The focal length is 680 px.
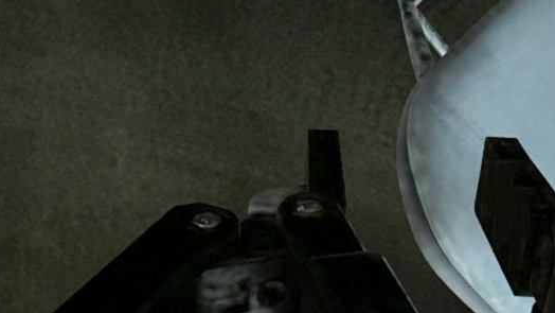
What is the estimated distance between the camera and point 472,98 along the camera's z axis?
1.365 ft

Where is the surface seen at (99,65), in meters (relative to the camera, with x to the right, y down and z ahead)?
(-0.293, -0.150, 1.132)

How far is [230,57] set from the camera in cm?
108.1

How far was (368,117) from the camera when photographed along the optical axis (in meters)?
1.070

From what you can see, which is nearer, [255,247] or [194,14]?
[255,247]

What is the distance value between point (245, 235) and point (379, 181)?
3.268 ft

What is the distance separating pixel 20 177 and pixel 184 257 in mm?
1225

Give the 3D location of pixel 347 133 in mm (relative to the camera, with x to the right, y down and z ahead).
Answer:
(112, -37, 1087)

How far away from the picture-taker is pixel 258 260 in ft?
0.390

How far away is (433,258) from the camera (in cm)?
41.6

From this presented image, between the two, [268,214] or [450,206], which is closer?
[268,214]

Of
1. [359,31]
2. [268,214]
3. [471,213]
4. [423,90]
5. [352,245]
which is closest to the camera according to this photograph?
[352,245]

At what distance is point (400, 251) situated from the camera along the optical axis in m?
1.146

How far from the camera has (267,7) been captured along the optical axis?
1039 mm

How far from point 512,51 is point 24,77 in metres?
0.954

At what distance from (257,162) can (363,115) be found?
19.7 centimetres

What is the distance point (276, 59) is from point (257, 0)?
0.310 feet

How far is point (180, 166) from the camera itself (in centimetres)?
117.1

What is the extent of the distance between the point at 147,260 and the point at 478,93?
0.344m

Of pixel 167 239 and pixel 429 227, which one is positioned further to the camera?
pixel 429 227

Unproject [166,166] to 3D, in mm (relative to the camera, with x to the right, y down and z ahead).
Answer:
(-190, 16, 1177)

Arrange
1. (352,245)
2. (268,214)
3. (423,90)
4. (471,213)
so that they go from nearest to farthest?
1. (352,245)
2. (268,214)
3. (471,213)
4. (423,90)

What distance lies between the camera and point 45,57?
3.765 feet
